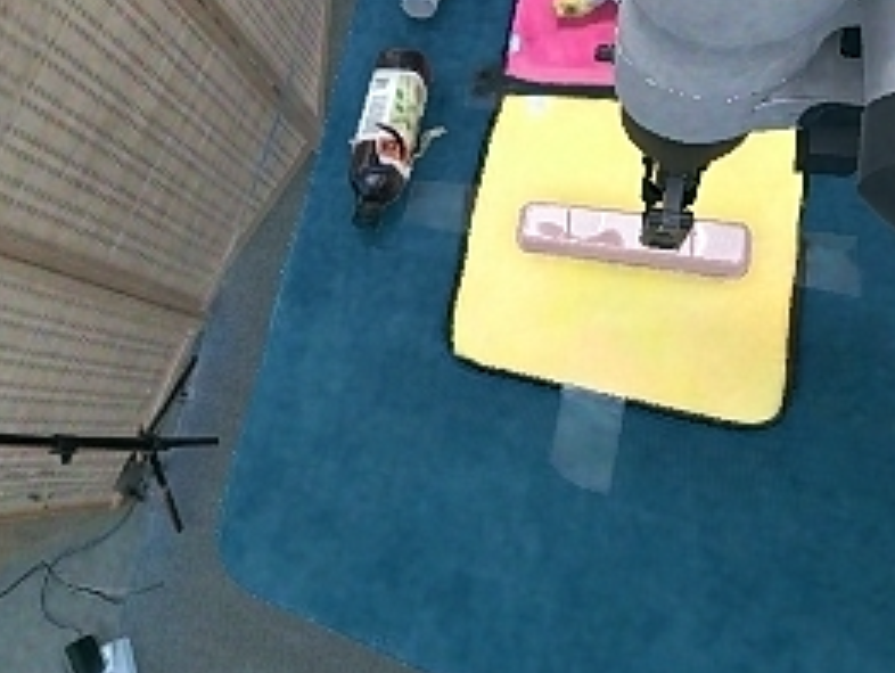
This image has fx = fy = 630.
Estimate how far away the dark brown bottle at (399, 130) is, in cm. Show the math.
True span ≈ 16.9 cm
Edge pixels: (374, 208), (424, 58)
Apparent span = √((424 - 374)² + (208 - 58)²) = 158 px
Distance = focal length · true span / apparent span = 630 · 16.9 / 158 = 67.4 cm
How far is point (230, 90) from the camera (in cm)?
123.6
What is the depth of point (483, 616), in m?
0.545
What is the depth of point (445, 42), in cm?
72.0
